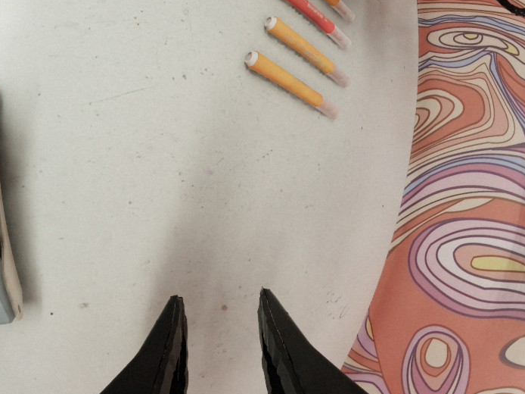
**Question:** how much do we translate the arm in the plane perpendicular to the gripper's axis to target the orange pen located at (285,80)
(Unit: mm) Say it as you would aloud.
**Answer:** right by sixty-six millimetres, up by fifty-three millimetres

**Question:** What two moves in the plane perpendicular to the gripper's axis would put the TCP in line with the surface at (25,24) (mm)? Say it as you would aloud.
**Answer:** left by one hundred twenty-eight millimetres, up by one hundred thirteen millimetres

**Question:** What is the fingertip distance to the surface at (4,207) (mm)? Say it as you would aloud.
**Answer:** one hundred fifty-five millimetres

**Question:** Tell me whether the surface at (274,261) sits left of the fingers.
**Answer:** no

